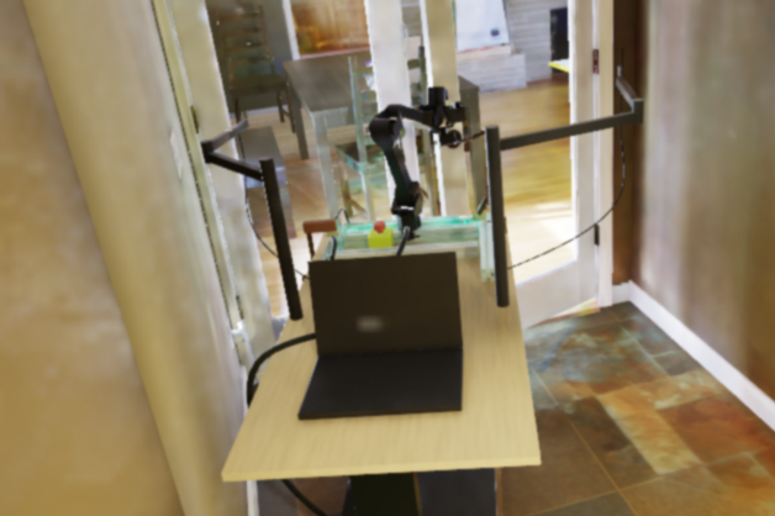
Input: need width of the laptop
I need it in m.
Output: Roughly 0.34 m.
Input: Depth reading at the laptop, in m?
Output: Roughly 1.74 m.
